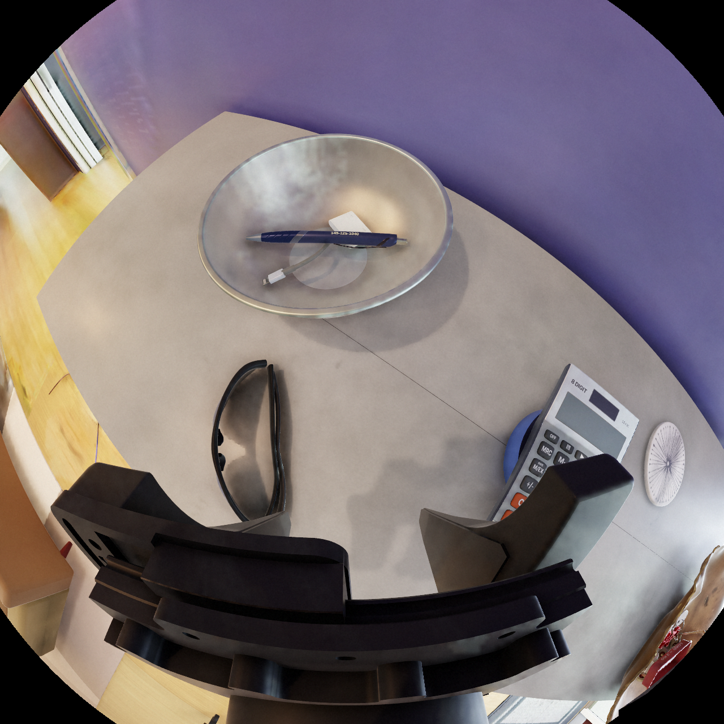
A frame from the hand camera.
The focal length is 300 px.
Q: The white round disc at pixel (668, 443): how far in front of the fingers, along the direction the hand points in cm? Round it. Number only.
A: 5
Q: Based on the hand-eye camera, up or down to aim at the blue pen?
A: up
Q: how to center the jaws on pixel (399, 245)? left or right, up or down, how much
(Unit: cm) Round it. Number only. Count right and up as positive.
A: [+4, +13]
Q: Going 40 cm along the direction the fingers point: short of the blue pen still? True or false?
A: False.
Q: Tell me how the hand must move, in its own frame, to be at pixel (464, 266). (Unit: cm) Round it. Number only. Positive means right and up and forward.
A: [+11, +12, +18]
Q: After going 8.4 cm forward, am I still short of the sunglasses near (218, 467)? True or false?
A: False.
